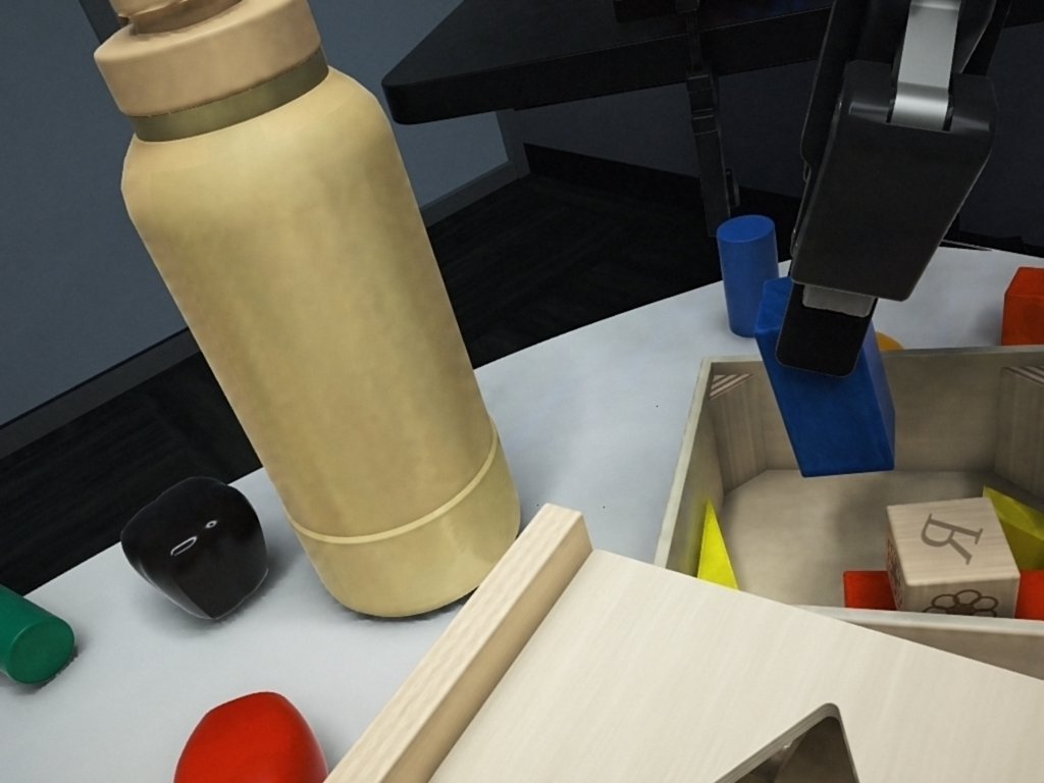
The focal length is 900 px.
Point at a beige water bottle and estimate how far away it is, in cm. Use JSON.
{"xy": [261, 213], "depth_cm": 27.2}
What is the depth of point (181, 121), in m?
0.269
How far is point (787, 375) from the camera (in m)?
0.270
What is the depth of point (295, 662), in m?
0.373
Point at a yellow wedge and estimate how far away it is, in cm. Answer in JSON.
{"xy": [717, 560], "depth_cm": 31.9}
